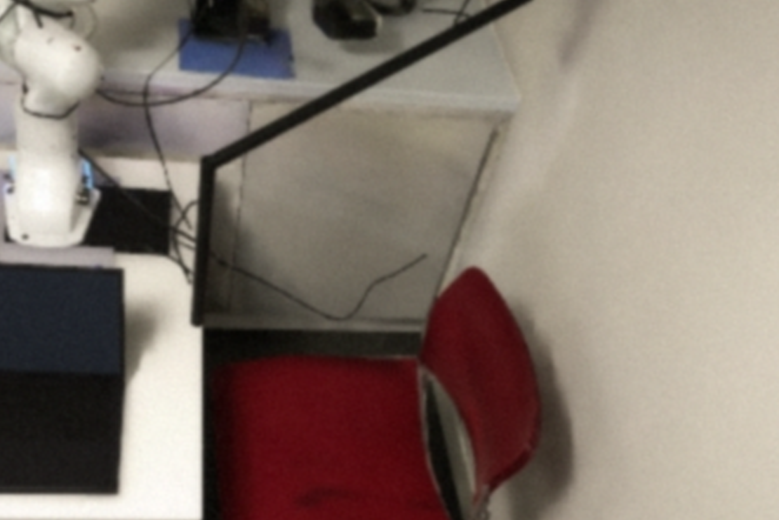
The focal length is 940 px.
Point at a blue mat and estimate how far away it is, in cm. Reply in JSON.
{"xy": [281, 52], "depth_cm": 213.2}
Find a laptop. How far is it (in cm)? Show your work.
Pixel: (5, 342)
Edge pixels: (11, 493), (18, 264)
Size in the image = √((18 - 11)² + (493 - 264)²) = 229 px
Actual size ≈ 36.8 cm
Depth = focal length · actual size / size in the image = 940 · 36.8 / 229 = 151.1 cm
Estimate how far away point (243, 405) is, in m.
1.97
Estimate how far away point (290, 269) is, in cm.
255.1
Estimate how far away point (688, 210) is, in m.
1.52
